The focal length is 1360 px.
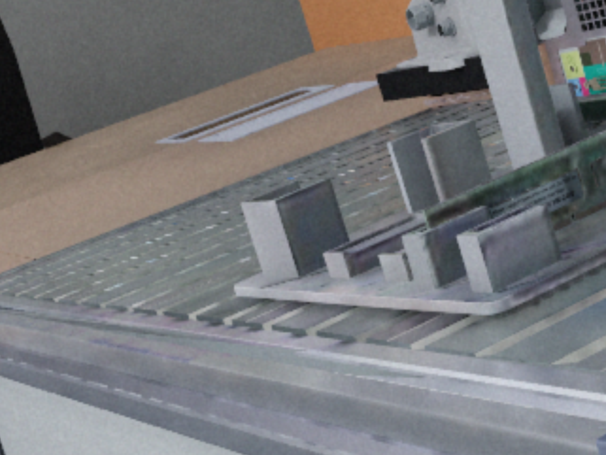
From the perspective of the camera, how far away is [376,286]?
575mm

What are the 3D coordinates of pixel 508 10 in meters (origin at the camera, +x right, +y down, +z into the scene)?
(0.098, -0.104, 0.650)

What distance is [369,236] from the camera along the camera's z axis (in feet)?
2.06

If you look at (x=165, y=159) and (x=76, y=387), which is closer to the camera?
(x=76, y=387)

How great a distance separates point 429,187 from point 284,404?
0.781 feet

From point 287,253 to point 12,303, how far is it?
0.31 m

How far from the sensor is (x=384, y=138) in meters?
1.12

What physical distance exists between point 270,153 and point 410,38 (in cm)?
92.9

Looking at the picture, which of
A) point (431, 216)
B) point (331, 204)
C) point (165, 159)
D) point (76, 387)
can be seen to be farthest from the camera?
point (165, 159)

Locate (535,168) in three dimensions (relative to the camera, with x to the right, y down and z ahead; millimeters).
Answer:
(98, -25, 571)

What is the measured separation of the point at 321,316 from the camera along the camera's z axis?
0.58m

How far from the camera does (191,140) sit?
2.10 meters

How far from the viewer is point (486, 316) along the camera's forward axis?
51.6 centimetres

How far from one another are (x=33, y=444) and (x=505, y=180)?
1.594 feet

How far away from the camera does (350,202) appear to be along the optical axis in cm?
86.2

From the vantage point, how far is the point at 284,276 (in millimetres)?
654

